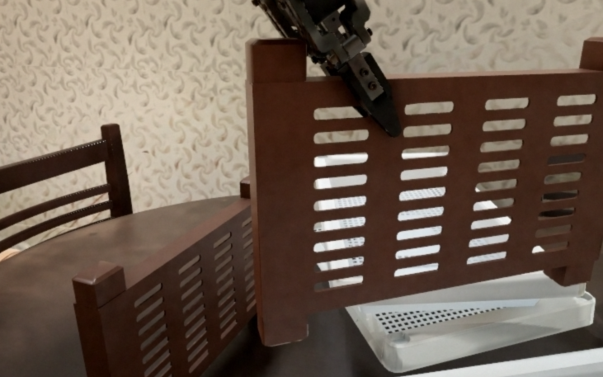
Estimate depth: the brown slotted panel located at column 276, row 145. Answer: ~28.9 centimetres.
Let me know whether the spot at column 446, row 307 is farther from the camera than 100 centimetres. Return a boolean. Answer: False
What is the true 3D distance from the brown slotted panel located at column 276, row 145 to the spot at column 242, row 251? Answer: ~34.1 centimetres.
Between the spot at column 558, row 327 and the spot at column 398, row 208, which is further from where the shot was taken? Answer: The spot at column 558, row 327.
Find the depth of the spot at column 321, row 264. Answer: ~75.9 centimetres.
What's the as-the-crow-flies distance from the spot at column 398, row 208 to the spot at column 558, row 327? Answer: ~40.0 centimetres.
